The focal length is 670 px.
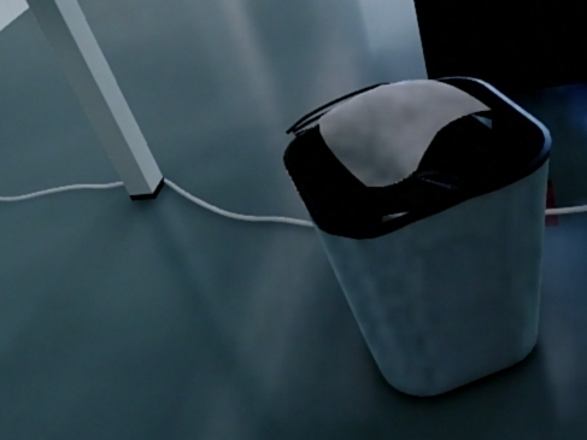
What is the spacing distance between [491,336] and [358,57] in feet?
2.864

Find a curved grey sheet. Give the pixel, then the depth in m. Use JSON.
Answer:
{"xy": [368, 123], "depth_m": 0.666}

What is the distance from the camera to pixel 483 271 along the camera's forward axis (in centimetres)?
62.2

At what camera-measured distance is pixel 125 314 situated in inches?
38.56

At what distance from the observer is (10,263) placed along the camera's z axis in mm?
1178

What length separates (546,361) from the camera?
0.726 m

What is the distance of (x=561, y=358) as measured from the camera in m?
0.724

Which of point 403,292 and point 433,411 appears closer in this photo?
point 403,292

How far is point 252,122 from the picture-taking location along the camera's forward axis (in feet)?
4.370

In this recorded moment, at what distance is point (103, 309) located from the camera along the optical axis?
1.003 m

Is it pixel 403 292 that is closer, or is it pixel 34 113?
pixel 403 292

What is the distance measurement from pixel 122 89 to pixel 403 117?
1.157 meters

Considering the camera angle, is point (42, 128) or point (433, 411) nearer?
point (433, 411)

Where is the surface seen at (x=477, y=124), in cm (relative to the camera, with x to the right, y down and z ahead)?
(17.6, -9.1, 65.1)

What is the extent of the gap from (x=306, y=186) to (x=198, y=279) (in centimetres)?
35.4

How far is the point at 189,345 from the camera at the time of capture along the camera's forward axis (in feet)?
2.927

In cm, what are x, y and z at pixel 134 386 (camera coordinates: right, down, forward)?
(-20.5, 21.4, 86.2)

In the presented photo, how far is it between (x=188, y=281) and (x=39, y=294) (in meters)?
0.271
